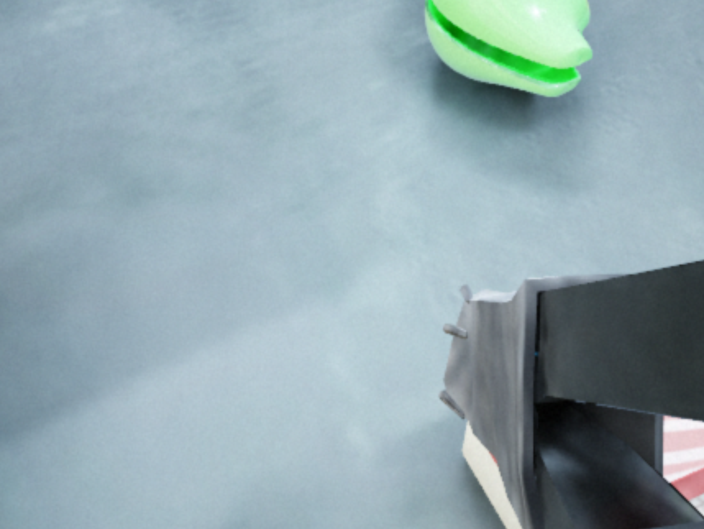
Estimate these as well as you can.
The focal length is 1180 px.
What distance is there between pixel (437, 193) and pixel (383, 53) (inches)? about 1.6 in
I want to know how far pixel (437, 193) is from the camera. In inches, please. about 9.0 in
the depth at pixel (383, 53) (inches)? about 10.0 in
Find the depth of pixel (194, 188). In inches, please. about 9.0 in
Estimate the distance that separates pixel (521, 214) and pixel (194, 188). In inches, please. about 2.5 in
